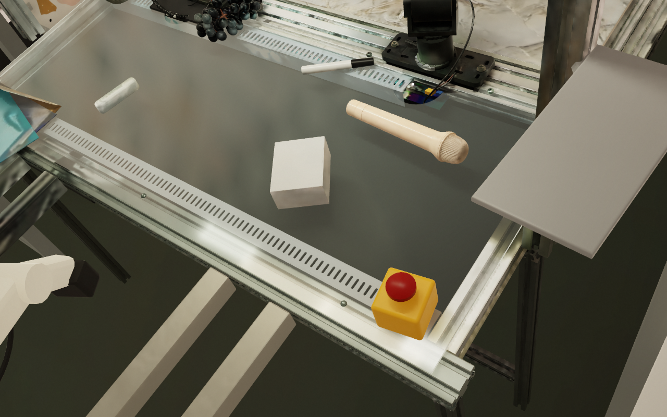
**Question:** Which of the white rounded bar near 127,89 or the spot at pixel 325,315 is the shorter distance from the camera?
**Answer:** The spot at pixel 325,315.

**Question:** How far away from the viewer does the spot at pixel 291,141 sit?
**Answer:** 3.5 ft.

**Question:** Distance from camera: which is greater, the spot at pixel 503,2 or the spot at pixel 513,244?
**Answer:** The spot at pixel 503,2.

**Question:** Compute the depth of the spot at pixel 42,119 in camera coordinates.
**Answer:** 4.3 ft.

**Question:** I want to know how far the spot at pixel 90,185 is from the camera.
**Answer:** 3.9 ft.

